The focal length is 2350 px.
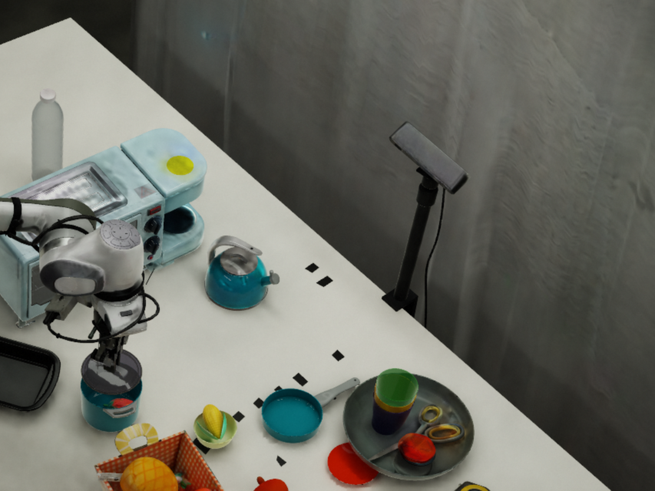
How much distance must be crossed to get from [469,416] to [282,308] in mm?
444

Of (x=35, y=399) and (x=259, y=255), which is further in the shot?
(x=259, y=255)

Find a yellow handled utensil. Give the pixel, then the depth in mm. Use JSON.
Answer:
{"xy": [451, 437], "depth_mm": 4365}

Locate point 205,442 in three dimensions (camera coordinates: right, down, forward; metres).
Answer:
(-0.223, 0.359, 4.287)

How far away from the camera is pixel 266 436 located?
435.4 centimetres

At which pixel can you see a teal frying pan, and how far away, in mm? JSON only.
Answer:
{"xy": [301, 413], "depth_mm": 4396}

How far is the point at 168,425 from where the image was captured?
435.0 cm

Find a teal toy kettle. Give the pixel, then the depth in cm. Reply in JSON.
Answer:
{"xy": [252, 291], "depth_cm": 453.6}

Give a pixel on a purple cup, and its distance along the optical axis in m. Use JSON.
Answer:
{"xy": [380, 416], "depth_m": 4.325}

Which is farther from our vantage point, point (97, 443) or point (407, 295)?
point (407, 295)

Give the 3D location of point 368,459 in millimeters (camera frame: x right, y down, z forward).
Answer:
(74, 390, 4281)

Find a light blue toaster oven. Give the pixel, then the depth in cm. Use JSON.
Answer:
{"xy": [158, 178], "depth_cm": 448.6}

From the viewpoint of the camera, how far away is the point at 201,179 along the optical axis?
4508mm

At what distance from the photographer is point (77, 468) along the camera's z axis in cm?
426.3

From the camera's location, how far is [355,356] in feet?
14.788

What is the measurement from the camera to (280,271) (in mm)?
4637

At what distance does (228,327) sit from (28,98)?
2.408 feet

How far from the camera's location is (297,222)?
4.731 meters

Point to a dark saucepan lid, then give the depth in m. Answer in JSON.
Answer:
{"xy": [109, 382], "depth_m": 4.244}

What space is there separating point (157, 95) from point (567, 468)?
48.17 inches

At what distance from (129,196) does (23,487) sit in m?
0.601

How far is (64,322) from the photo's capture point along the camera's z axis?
4494mm
